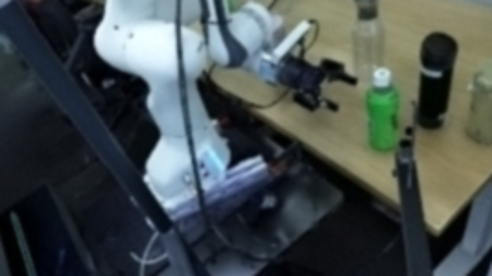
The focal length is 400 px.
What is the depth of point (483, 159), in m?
0.848
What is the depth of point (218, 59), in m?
0.902
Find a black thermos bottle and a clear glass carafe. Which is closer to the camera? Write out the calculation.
Black thermos bottle: pixel (439, 91), depth ≈ 85.2 cm
Clear glass carafe: pixel (367, 43), depth ≈ 100.1 cm
Compare the depths: 85.2 < 100.1
Closer: black thermos bottle
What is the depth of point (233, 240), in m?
0.865
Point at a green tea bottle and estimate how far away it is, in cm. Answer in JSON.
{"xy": [384, 131], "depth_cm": 87.4}
